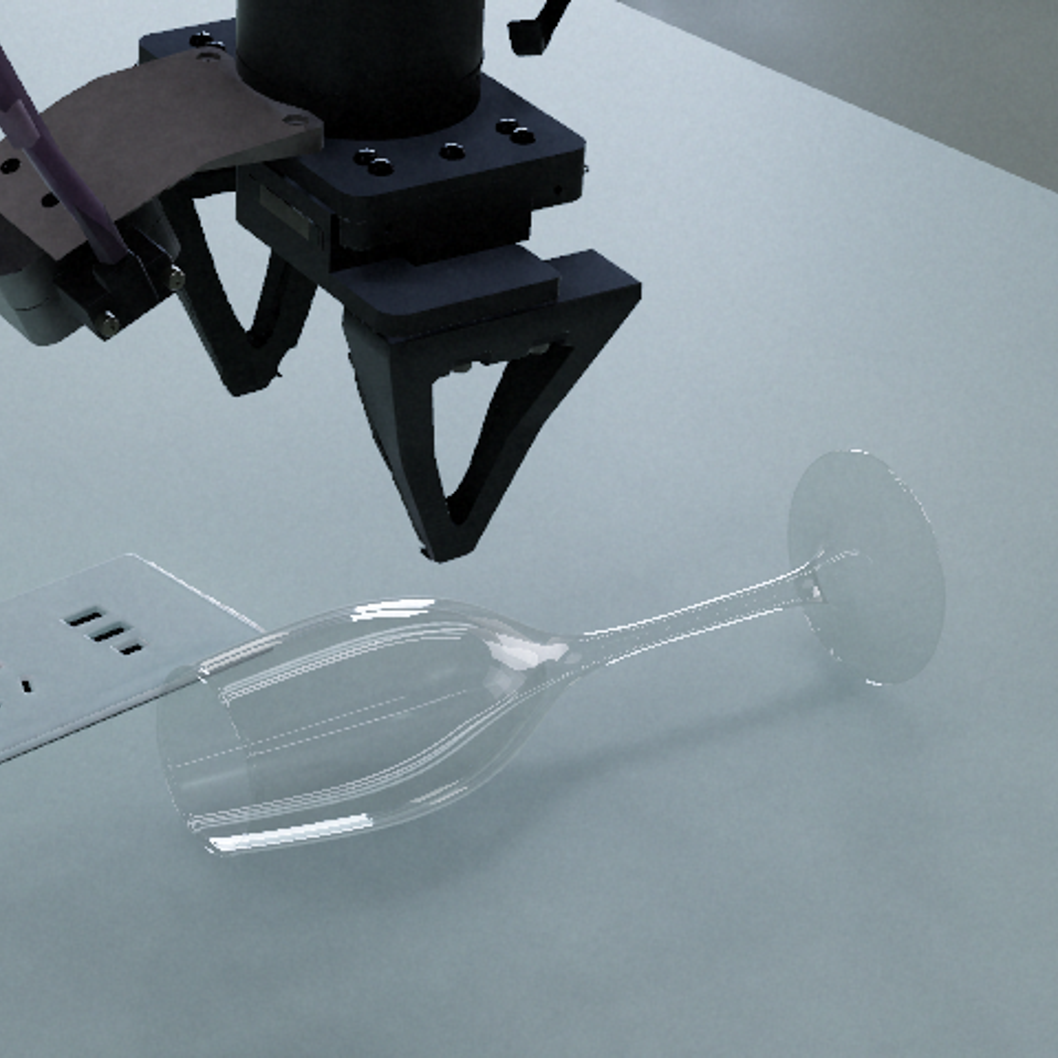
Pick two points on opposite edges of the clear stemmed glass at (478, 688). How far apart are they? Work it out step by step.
Physical size ≈ 22.2 cm
Edges: (167, 787), (936, 545)
Apparent size = √((936 - 167)² + (787 - 545)²) = 806 px
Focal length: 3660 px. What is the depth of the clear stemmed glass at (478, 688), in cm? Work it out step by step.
Depth = focal length · physical size / apparent size = 3660 · 22.2 / 806 = 100.8 cm
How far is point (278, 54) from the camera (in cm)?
82.4
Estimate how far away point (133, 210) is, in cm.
80.5
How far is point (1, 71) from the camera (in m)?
0.761
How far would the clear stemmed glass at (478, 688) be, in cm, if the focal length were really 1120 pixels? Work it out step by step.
Depth = focal length · physical size / apparent size = 1120 · 22.2 / 806 = 30.8 cm
